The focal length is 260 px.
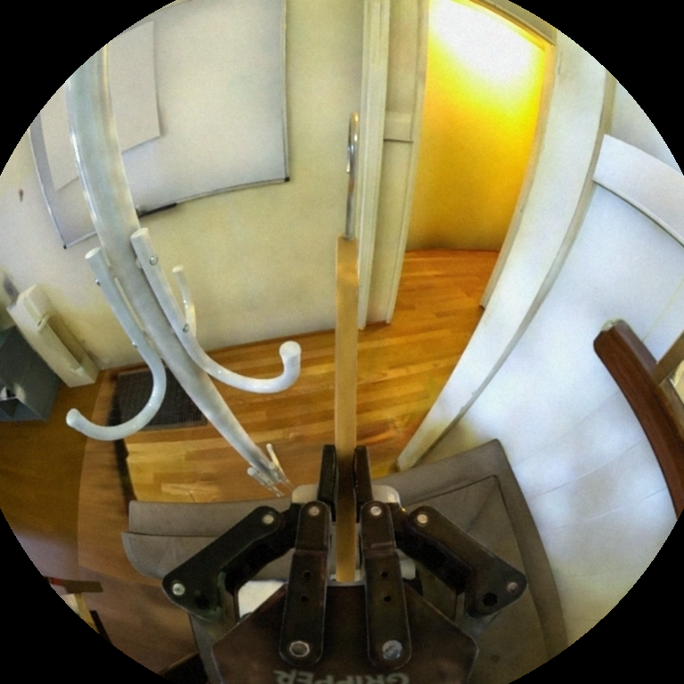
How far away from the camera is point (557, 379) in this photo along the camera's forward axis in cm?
31.7

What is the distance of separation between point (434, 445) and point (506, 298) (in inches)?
21.97

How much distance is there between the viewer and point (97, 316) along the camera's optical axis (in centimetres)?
107.3

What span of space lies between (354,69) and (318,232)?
0.784 meters

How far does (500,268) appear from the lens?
159.3cm

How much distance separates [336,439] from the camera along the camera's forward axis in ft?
0.421

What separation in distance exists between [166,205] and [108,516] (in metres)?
1.546

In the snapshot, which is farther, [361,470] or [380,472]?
[380,472]

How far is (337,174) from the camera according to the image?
0.967m

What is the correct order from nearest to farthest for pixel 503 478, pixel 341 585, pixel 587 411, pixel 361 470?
1. pixel 341 585
2. pixel 361 470
3. pixel 587 411
4. pixel 503 478

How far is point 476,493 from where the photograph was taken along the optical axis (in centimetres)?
39.6

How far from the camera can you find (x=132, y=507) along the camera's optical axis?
33.8cm

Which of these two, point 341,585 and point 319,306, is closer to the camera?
point 341,585

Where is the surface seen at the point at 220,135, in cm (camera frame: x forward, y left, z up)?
(70.9, 46.7, 79.1)

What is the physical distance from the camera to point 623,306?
186mm

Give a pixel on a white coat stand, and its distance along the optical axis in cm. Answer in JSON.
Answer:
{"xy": [105, 172], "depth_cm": 10.2}

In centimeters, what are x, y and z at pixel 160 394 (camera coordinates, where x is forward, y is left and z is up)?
(25.3, 21.3, -6.1)

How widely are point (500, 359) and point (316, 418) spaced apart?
0.978 meters
